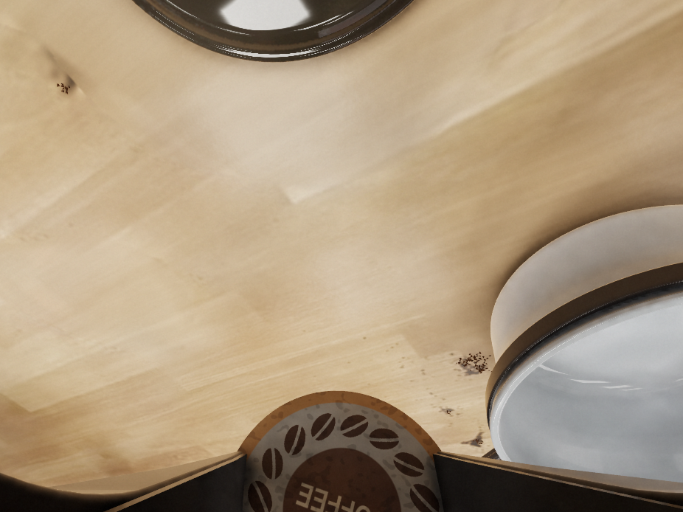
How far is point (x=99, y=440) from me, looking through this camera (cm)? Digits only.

31.9

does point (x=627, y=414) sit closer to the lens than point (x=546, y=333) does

no

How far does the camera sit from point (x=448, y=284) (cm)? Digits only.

19.3

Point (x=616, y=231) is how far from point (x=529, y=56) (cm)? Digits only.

6.5

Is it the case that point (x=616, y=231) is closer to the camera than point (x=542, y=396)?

yes

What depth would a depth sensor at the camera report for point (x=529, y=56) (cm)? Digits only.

13.6

